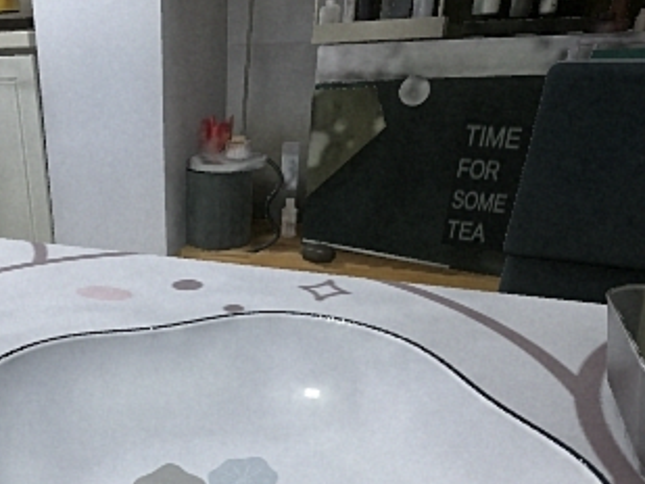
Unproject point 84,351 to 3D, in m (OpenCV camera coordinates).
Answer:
(-0.098, 0.044, 0.246)

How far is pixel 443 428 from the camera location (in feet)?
0.77

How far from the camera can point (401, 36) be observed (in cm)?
186.9

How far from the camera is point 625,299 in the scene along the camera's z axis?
325 mm

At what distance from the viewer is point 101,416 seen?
237 mm

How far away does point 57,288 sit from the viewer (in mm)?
396

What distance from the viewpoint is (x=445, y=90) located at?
74.60 inches

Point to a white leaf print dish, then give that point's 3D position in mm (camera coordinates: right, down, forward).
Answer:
(322, 474), at (-1, 85, 231)

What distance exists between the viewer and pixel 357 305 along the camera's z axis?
40.1 centimetres

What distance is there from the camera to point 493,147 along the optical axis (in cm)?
190.0
